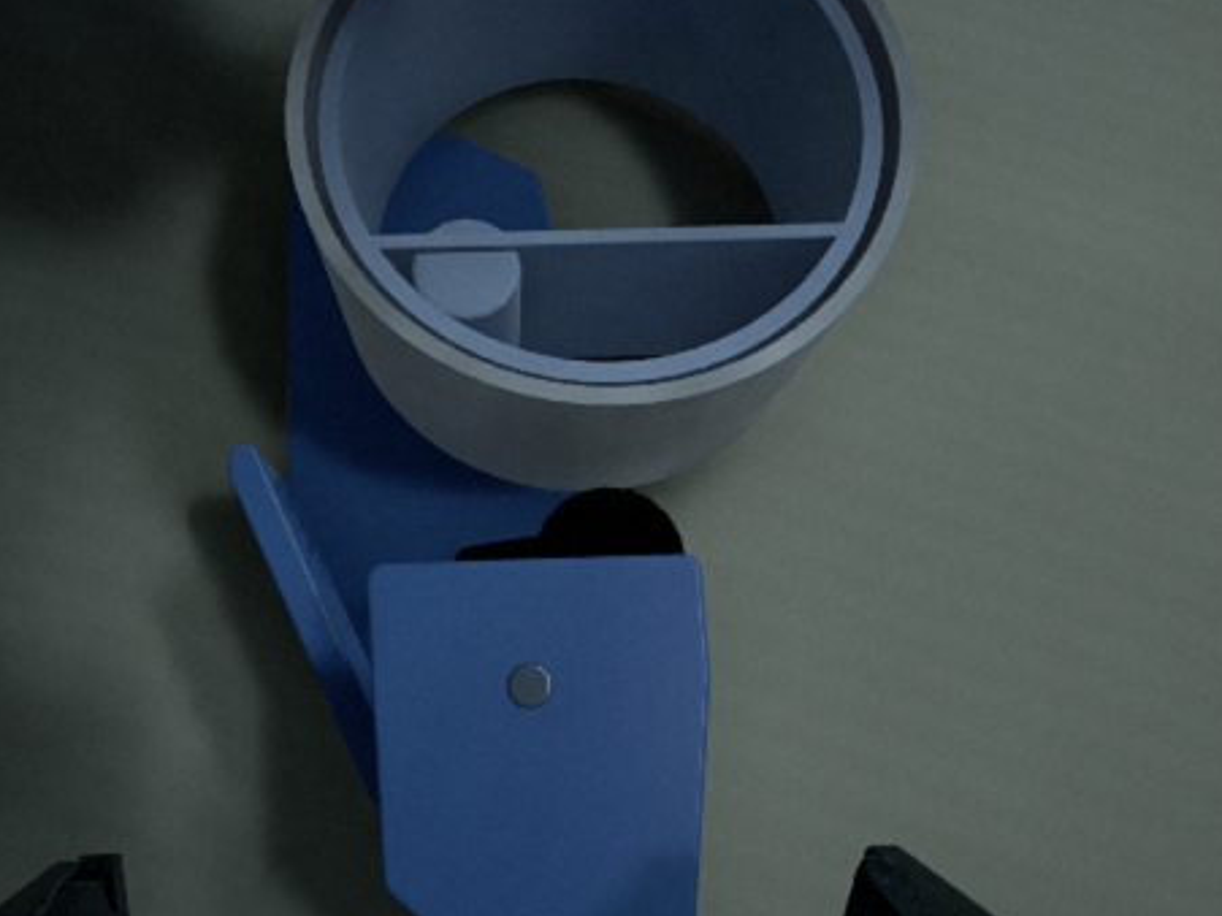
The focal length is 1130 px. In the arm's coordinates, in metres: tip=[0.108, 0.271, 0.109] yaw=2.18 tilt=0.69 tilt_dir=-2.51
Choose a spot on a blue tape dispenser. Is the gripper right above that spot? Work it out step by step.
Blue tape dispenser: at (543, 649)
Spot straight below the gripper: (488, 878)
Error right in the picture: about 0.006 m
Error up in the picture: about 0.024 m
Picture right, in the arm's axes = (cos(yaw), sin(yaw)) = (cos(2.18), sin(2.18)) = (-0.572, 0.820)
Picture up, in the arm's axes = (-sin(yaw), cos(yaw)) = (-0.820, -0.572)
Move = error right * picture right + error up * picture up = 0.006 * (-0.572, 0.820) + 0.024 * (-0.820, -0.572) = (-0.023, -0.009) m
Goal = tip + move = (0.108, 0.271) + (-0.023, -0.009) = (0.085, 0.262) m
Distance to move = sqrt((-0.023)^2 + (-0.009)^2) = 0.025 m
Lined up (within 0.02 m)? 0.025 >= 0.02, so no
